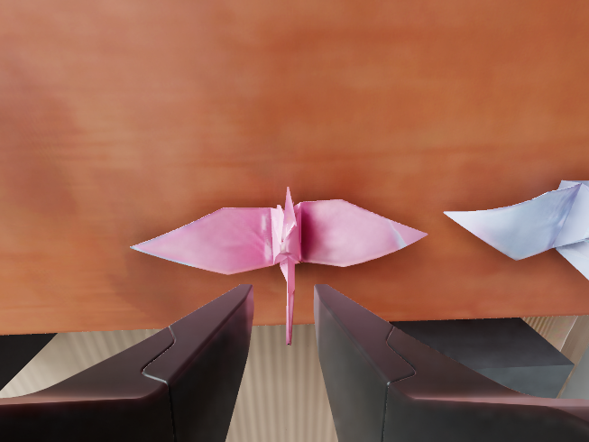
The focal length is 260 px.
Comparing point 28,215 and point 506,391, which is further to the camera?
point 28,215

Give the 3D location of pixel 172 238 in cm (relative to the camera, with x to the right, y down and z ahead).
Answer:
(-5.1, 0.7, 10.8)

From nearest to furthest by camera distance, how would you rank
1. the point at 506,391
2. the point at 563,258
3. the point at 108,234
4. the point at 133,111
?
the point at 506,391
the point at 133,111
the point at 108,234
the point at 563,258

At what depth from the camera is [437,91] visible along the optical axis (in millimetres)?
116

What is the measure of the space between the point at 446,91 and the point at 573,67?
53 millimetres

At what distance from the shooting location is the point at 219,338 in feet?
0.17

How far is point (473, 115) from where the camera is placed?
0.12m

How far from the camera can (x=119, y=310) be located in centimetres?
15.2

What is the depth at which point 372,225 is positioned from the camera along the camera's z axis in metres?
0.12

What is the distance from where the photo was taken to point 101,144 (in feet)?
0.38

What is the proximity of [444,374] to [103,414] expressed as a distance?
0.137 feet

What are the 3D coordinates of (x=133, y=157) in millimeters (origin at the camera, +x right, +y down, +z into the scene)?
(-75, -29, 119)

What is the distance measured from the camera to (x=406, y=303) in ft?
0.53

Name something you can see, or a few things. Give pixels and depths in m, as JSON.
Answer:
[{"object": "pink origami crane", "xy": [291, 244], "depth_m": 0.116}]

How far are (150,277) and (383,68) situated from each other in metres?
0.15

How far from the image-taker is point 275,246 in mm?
117

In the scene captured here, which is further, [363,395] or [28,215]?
[28,215]

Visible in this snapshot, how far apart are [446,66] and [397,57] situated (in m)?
0.02
